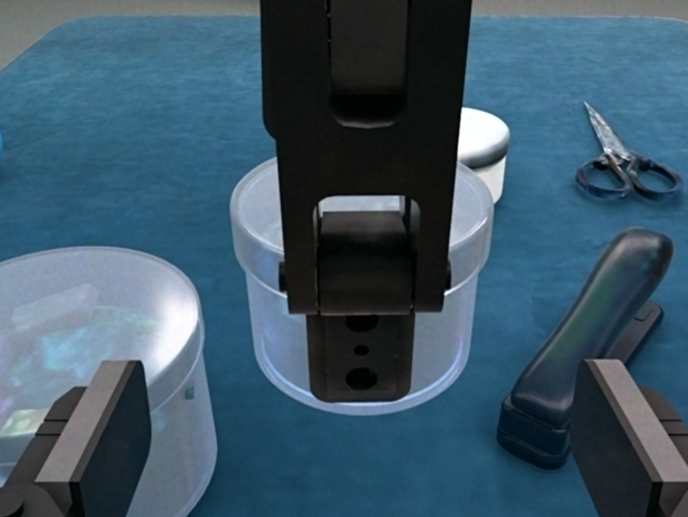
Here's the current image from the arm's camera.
Input: How far is the black stapler at pixel (x=530, y=423) located from the scissors at pixel (x=610, y=141)? A rough figure will do.
Output: It comes to 12 inches.
Input: Tell me whether the black stapler at pixel (x=530, y=423) is closer to the camera than the scissors at pixel (x=610, y=141).
Output: Yes
Input: Looking at this photo, what's the depth of pixel (x=53, y=459)? A rough figure will do.
Output: Depth: 5 inches.
Input: If I'm looking through this camera, how far away is pixel (x=594, y=436)? A rough figure will do.
Output: Roughly 5 inches from the viewpoint.
